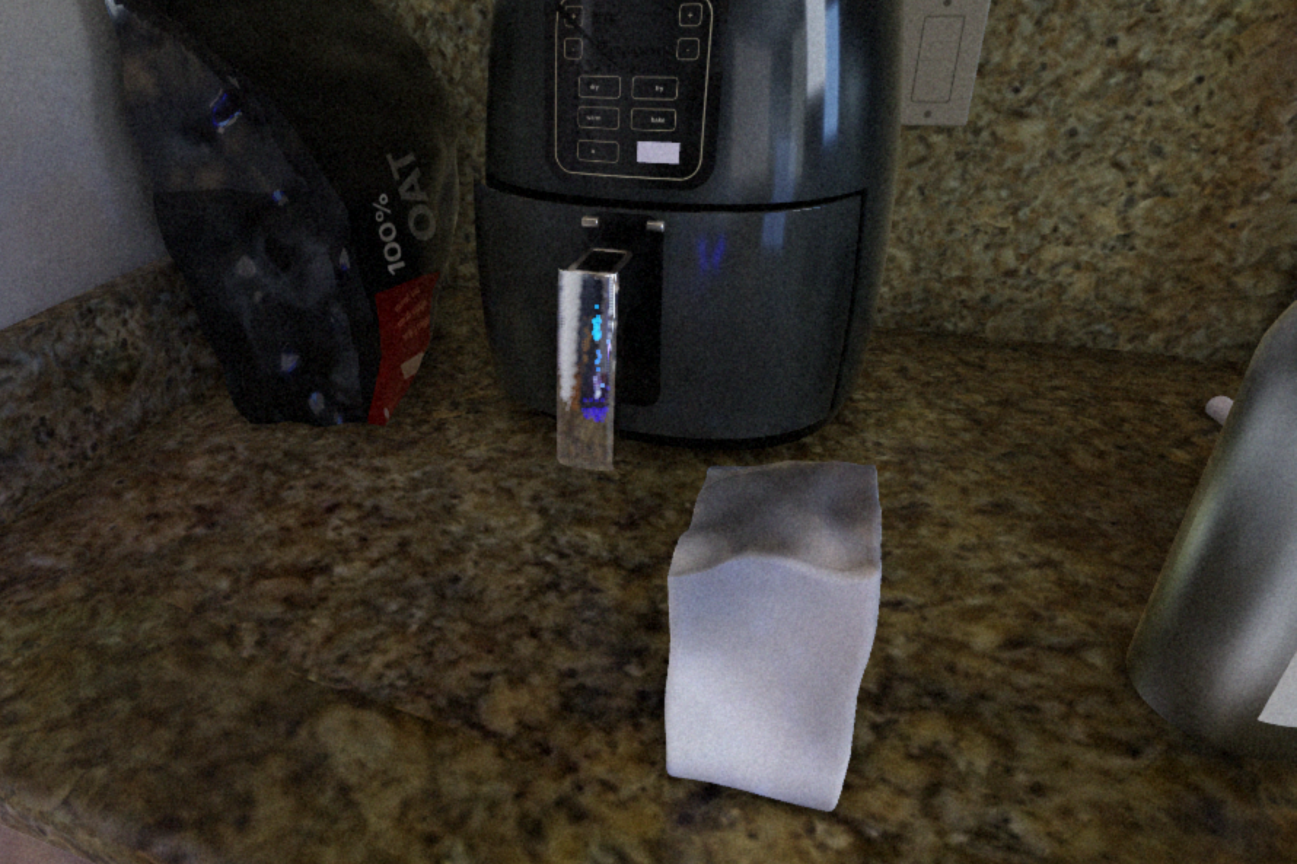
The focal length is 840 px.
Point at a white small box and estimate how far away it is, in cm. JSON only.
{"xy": [778, 625], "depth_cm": 29.5}
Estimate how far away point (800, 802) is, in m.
0.34
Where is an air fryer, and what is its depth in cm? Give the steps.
Position in the image: (679, 354)
Endpoints: (483, 319), (843, 339)
Apparent size = √((843 − 483)² + (339 − 319)²) = 361 px
True size ≈ 23.7 cm
Distance from the camera = focal length × true size ÷ apparent size = 840 × 23.7 ÷ 361 = 55.1 cm
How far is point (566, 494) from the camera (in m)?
0.54
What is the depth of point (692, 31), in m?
0.44
